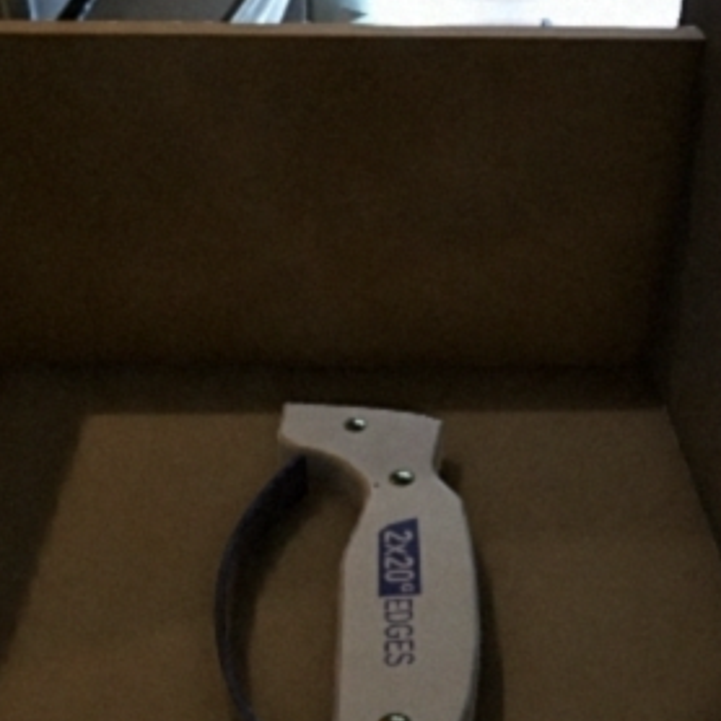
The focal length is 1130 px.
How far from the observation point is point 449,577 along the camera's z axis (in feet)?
0.91

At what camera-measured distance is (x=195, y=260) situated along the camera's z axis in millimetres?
358

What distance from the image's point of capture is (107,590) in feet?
0.96

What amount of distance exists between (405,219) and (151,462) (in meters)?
0.11

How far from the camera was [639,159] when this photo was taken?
1.111 feet

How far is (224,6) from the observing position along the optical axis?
0.89 meters

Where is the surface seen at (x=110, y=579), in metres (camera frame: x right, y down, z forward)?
(-0.065, 0.058, 0.297)

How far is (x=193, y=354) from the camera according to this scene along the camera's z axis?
0.38m

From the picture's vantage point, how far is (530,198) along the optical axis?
34.6cm

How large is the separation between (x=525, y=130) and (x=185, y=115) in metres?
0.10

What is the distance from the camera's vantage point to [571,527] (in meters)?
0.31

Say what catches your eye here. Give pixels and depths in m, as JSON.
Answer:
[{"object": "knife sharpener", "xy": [395, 566], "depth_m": 0.280}]

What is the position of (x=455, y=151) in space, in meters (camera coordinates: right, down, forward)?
(0.029, -0.062, 0.338)
